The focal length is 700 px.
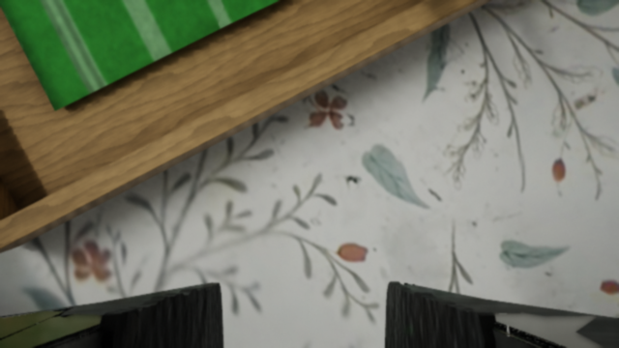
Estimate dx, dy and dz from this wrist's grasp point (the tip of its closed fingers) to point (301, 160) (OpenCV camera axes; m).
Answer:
(-0.002, -0.027, 0.165)

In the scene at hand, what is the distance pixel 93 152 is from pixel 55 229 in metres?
0.033

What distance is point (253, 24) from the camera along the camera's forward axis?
26.0cm

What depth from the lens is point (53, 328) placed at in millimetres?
48

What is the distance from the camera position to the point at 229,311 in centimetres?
26.7

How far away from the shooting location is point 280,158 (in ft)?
0.874

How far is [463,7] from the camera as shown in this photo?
8.98 inches

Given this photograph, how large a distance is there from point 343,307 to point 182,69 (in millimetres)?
109

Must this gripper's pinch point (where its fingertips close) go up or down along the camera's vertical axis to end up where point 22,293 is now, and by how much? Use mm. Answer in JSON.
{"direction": "down", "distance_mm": 23}

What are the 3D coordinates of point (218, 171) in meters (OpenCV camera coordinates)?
(-0.035, -0.001, 0.265)

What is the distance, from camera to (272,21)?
0.260 m

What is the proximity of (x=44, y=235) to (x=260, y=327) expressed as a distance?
0.290 ft

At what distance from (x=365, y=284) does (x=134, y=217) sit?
91 mm

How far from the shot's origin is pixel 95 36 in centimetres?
24.9

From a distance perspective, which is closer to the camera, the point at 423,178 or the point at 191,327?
the point at 191,327

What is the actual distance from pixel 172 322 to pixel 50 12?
0.685ft

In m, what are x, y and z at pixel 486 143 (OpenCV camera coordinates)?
(0.068, -0.012, 0.270)

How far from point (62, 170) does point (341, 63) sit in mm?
112

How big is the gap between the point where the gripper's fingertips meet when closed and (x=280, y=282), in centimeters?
16.7

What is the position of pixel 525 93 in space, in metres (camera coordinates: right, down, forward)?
(0.083, -0.031, 0.270)

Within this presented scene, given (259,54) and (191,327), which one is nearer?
(191,327)

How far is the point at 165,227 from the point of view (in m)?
0.265

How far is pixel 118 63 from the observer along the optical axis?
250 millimetres

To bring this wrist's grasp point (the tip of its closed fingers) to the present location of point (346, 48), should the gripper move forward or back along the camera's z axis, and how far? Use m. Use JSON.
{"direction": "forward", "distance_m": 0.125}
